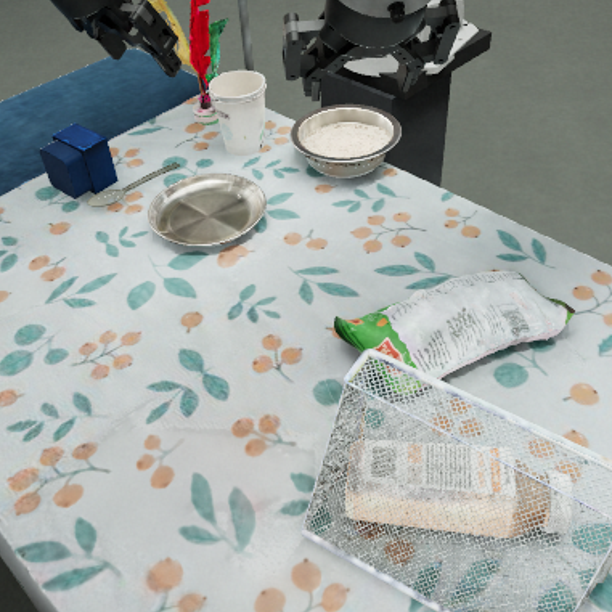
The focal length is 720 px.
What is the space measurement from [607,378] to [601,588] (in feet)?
0.638

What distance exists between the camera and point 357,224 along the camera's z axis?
31.76 inches

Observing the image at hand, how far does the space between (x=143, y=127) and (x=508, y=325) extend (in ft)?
1.943

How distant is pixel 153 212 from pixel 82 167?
0.109 m

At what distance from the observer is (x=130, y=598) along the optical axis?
508 millimetres

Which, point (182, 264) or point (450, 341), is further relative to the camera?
point (182, 264)

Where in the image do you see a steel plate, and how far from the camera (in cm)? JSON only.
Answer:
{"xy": [206, 199], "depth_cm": 85.3}

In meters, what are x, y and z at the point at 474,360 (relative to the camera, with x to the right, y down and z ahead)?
(0.148, 0.048, 0.639)

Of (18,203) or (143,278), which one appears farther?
(18,203)

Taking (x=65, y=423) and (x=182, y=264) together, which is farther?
(x=182, y=264)

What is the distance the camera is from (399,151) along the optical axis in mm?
1087

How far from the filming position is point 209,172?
0.898 metres

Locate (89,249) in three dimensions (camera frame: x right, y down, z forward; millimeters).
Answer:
(-245, -64, 798)

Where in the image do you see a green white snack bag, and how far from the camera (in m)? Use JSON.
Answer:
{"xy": [473, 310], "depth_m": 0.658}

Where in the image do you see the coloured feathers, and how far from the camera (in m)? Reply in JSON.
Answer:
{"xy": [211, 36], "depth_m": 0.907}

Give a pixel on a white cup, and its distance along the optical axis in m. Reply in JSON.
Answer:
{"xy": [244, 130], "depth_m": 0.893}

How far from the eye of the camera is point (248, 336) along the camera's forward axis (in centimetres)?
68.8

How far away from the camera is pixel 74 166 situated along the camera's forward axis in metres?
0.836

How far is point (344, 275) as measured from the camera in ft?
2.446

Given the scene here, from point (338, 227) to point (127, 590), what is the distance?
445 mm

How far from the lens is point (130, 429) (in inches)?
24.22

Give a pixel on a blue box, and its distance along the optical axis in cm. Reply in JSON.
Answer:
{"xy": [85, 155], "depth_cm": 83.7}
